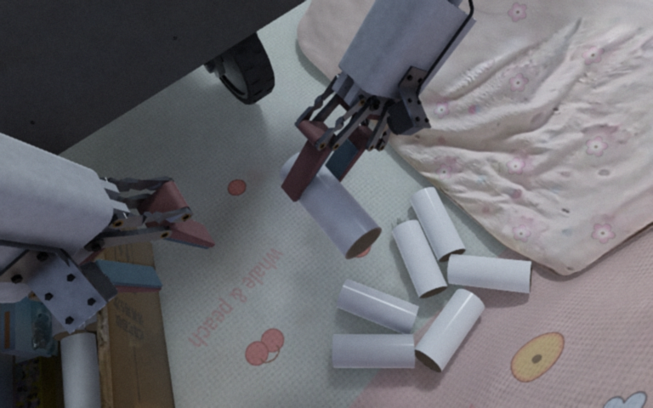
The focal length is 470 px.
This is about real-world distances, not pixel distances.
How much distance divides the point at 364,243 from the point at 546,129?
1.108 ft

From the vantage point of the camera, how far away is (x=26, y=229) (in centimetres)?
21.4

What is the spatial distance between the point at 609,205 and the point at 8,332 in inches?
28.96

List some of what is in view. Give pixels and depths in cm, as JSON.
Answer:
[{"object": "white paper tube", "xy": [344, 235], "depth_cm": 39.3}]

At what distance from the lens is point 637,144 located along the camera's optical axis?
0.53 metres

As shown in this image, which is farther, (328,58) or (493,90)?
(328,58)

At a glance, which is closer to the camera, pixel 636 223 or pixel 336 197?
pixel 336 197

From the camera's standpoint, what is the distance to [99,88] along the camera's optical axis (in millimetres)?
497

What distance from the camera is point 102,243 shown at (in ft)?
0.87

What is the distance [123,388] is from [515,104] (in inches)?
22.38

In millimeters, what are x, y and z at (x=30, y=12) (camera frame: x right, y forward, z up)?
(-254, 400, 164)

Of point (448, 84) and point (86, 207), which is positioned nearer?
point (86, 207)

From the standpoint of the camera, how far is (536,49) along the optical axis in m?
0.62

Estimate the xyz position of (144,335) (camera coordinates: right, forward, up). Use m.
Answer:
(-0.215, 0.551, -0.155)

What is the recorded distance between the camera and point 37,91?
17.86 inches

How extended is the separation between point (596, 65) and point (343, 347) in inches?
18.43

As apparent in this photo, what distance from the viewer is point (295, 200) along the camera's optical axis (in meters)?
0.42

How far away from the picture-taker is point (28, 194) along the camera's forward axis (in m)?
0.20
